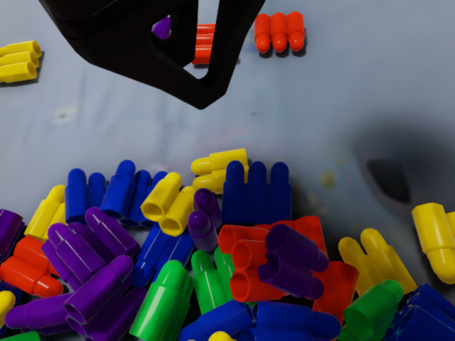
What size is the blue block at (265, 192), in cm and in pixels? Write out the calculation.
Actual size ≈ 4.2 cm
Opposite edges: (222, 191), (291, 193)
Size in the image = √((291 − 222)² + (193 − 191)²) = 69 px
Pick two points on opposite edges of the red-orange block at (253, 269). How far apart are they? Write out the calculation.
Actual size ≈ 3.7 cm
Opposite edges: (242, 226), (262, 300)
Size in the image = √((262 − 242)² + (300 − 226)²) = 77 px
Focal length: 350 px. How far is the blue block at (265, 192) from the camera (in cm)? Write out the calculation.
Distance = focal length × actual size / size in the image = 350 × 4.2 / 69 = 21.3 cm
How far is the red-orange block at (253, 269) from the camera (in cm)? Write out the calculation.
Distance = focal length × actual size / size in the image = 350 × 3.7 / 77 = 16.8 cm
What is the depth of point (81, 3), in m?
0.054
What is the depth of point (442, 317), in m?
0.163
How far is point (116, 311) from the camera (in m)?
0.185
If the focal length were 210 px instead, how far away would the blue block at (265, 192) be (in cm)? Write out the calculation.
Distance = focal length × actual size / size in the image = 210 × 4.2 / 69 = 12.8 cm
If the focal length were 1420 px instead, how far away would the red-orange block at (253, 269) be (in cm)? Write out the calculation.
Distance = focal length × actual size / size in the image = 1420 × 3.7 / 77 = 68.2 cm
